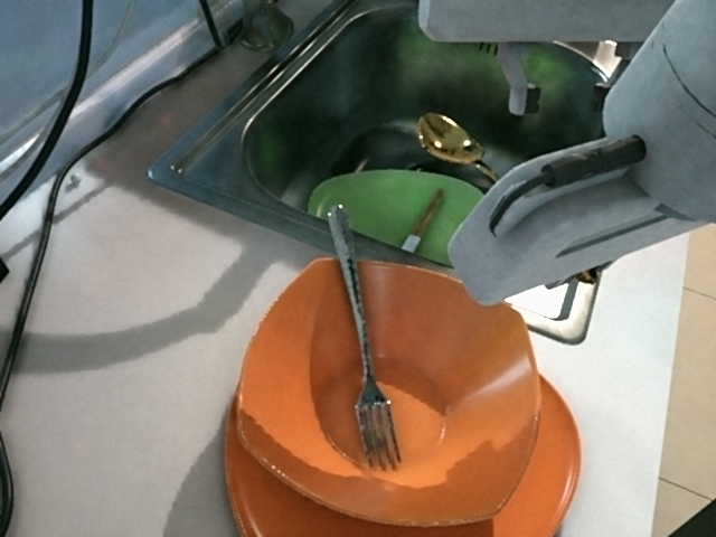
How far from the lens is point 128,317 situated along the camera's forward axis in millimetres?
507

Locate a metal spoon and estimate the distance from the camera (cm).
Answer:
[465,148], 48.0 cm

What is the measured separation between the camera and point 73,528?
0.399 m

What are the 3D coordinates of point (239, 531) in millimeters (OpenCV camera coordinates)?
(-74, 166, 406)

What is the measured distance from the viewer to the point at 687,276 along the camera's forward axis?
5.809ft

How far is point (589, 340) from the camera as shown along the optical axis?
1.745 ft

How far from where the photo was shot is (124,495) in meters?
0.415

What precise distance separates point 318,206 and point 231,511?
18.21 inches

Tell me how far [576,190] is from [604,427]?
10.91 inches

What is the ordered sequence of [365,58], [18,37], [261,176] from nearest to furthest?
[18,37] → [261,176] → [365,58]

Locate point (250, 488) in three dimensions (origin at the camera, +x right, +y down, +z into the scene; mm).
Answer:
(-69, 141, 412)

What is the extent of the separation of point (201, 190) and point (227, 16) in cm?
30.4

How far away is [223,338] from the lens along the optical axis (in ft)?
1.647

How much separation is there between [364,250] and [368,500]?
0.250 metres

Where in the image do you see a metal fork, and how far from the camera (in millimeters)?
[344,235], 480 millimeters

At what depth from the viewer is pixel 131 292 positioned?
52.4 centimetres

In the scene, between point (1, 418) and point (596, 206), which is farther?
point (1, 418)

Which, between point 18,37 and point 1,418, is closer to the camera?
point 1,418

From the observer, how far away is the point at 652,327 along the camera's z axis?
1.796ft
